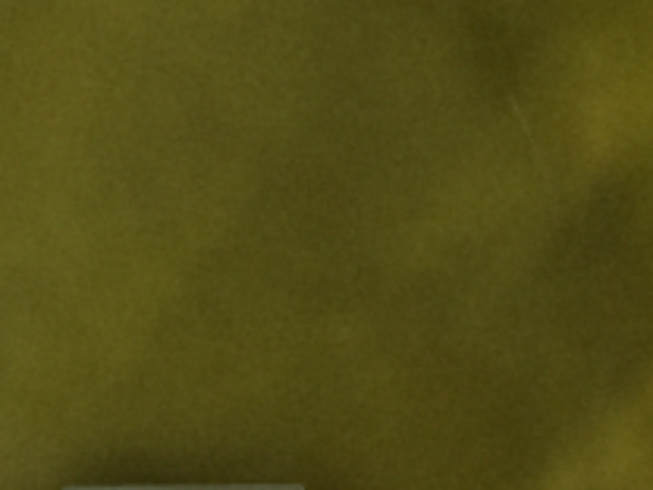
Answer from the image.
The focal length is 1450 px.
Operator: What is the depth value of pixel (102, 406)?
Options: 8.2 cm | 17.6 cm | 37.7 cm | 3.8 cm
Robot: 17.6 cm
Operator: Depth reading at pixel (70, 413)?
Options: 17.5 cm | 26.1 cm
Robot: 17.5 cm
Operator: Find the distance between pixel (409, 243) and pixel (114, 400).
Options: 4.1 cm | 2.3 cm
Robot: 4.1 cm
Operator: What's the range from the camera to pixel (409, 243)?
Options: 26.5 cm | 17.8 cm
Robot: 17.8 cm
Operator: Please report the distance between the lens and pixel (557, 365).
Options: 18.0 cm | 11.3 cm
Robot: 18.0 cm
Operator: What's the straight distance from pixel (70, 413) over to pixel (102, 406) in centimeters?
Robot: 0.4 cm
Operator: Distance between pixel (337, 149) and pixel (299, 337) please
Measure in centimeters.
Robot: 2.3 cm
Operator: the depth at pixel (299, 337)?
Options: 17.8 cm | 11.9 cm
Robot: 17.8 cm
